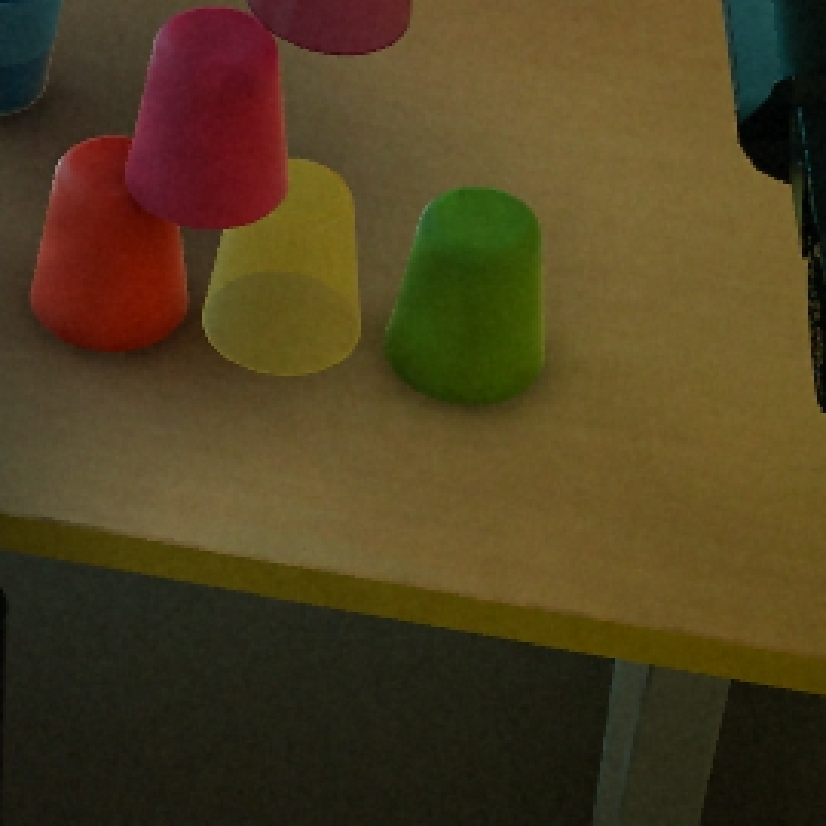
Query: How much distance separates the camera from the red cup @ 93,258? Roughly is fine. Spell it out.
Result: one hundred sixty-nine centimetres
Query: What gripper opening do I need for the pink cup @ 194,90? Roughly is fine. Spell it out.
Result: seven centimetres
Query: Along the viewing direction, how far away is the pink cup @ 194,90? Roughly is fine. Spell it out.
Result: one hundred sixty-two centimetres
